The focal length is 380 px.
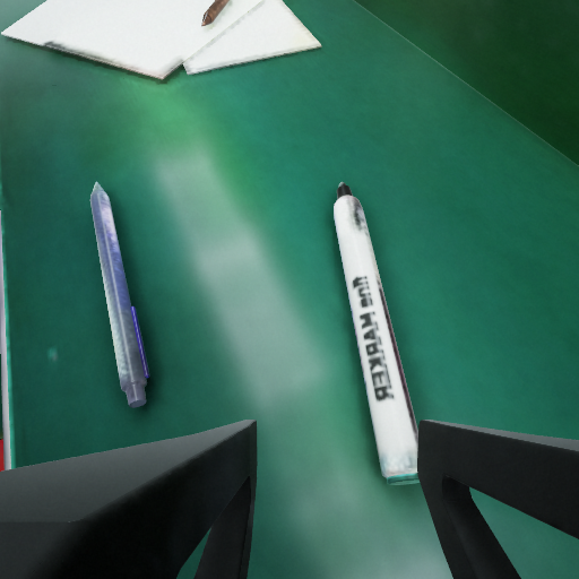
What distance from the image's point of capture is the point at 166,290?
0.643ft

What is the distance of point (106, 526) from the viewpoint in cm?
2.3

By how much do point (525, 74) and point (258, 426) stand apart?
343 mm

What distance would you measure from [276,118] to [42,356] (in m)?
0.214

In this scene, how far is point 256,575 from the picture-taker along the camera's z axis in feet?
0.427

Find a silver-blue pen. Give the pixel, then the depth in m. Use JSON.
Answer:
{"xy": [132, 387], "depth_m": 0.158}

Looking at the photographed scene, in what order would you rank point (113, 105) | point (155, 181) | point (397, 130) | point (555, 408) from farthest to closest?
point (113, 105) → point (397, 130) → point (155, 181) → point (555, 408)

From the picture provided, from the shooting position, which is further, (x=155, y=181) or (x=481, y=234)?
(x=155, y=181)

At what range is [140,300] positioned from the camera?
0.633 feet

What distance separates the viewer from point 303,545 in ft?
0.441

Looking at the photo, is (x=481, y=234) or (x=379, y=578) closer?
(x=379, y=578)

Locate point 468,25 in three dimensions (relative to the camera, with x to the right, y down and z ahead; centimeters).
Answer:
(16.8, -24.8, 35.7)

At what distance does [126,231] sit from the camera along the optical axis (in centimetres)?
21.9

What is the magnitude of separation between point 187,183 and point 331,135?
0.106 metres

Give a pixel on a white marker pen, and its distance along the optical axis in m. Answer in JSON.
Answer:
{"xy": [350, 214], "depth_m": 0.200}

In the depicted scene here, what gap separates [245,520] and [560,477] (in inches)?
2.14

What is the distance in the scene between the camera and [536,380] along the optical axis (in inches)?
6.52

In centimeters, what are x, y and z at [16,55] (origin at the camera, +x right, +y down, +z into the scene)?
(-24.3, -20.8, 33.9)

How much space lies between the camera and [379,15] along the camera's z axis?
1.224 ft

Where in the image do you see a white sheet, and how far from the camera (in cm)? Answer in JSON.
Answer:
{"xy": [247, 36], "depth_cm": 34.4}
